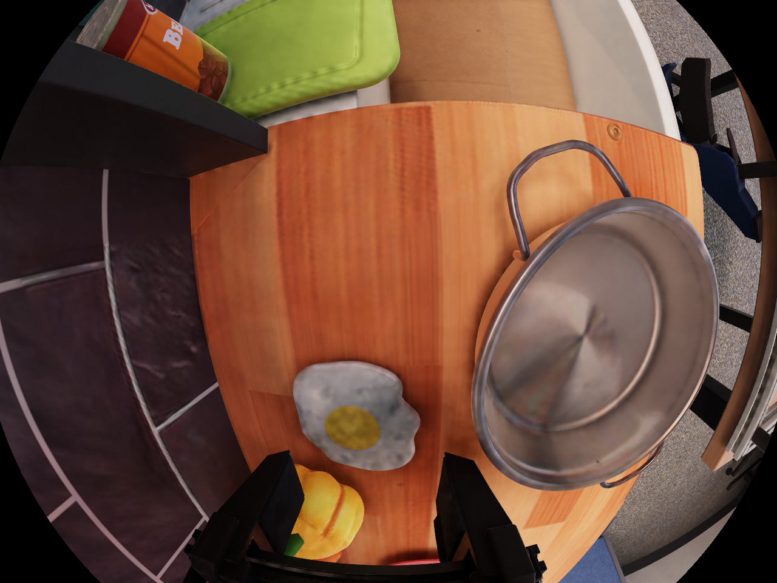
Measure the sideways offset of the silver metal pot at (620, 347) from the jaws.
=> Right 10.2 cm
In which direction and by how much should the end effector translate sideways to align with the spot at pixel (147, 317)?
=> Left 8.5 cm
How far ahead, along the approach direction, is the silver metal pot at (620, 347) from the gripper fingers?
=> 1.2 cm
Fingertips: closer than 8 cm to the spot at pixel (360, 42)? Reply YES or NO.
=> NO
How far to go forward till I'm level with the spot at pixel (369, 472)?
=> 2.9 cm
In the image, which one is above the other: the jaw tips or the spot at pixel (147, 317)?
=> The spot at pixel (147, 317)
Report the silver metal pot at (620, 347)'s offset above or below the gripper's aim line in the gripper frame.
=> Up 4.7 cm
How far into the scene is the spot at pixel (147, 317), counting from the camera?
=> 8.1 cm
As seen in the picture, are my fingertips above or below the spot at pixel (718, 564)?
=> Above
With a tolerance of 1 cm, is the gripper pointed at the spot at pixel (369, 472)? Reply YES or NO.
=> NO
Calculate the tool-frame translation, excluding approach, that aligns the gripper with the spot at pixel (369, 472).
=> Left 0.2 cm, down 2.3 cm
